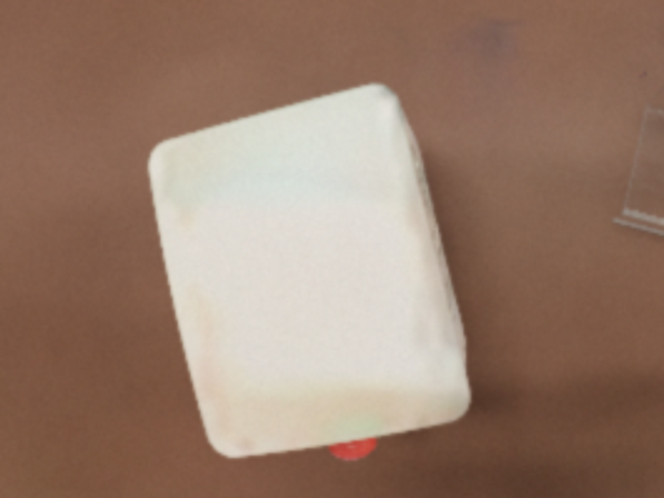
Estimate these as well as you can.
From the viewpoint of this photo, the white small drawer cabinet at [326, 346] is 28.9 centimetres away.
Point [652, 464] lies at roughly 39.7 centimetres from the camera.
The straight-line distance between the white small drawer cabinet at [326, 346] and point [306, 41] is 26.2 centimetres.
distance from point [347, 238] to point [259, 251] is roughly 4.4 centimetres
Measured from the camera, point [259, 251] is 29.5 centimetres away.
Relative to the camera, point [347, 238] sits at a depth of 28.6 centimetres.
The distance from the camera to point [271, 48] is 45.5 centimetres.
